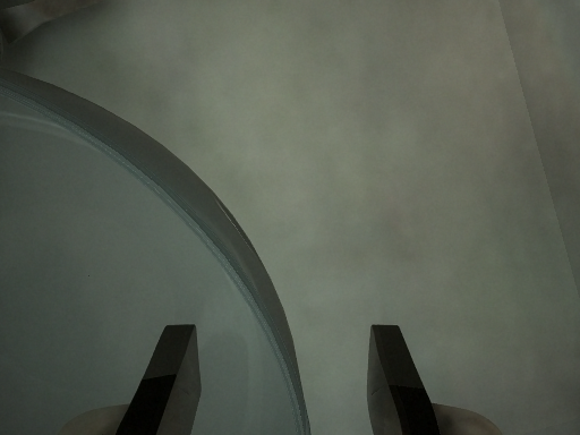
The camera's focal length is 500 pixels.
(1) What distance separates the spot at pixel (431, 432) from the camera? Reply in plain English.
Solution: Somewhere near 85 mm.
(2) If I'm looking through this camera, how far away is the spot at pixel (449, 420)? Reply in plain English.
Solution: 92 mm or so.
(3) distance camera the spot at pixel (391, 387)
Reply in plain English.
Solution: It's roughly 96 mm from the lens.
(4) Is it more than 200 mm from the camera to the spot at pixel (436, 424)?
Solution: no
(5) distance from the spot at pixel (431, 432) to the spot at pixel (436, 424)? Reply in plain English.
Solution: Roughly 3 mm in a straight line.
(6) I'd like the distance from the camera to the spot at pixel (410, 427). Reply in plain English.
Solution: Somewhere near 86 mm.
